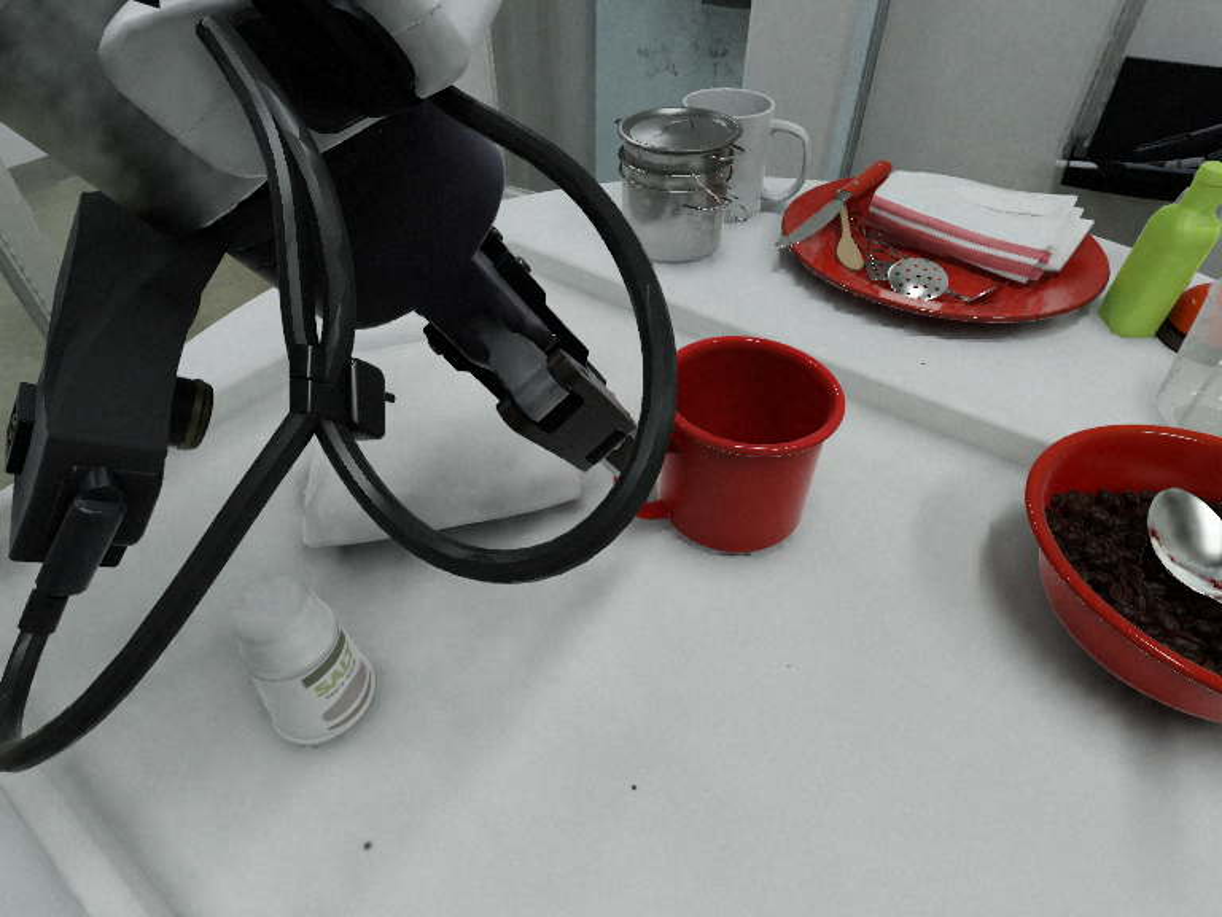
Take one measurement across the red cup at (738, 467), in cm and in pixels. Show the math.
Actual size ≈ 11.3 cm
Endpoints: (718, 550), (771, 340)
Apparent size = √((771 − 718)² + (550 − 340)²) = 217 px
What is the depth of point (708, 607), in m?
0.348
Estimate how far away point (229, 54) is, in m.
0.115
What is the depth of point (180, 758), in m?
0.295
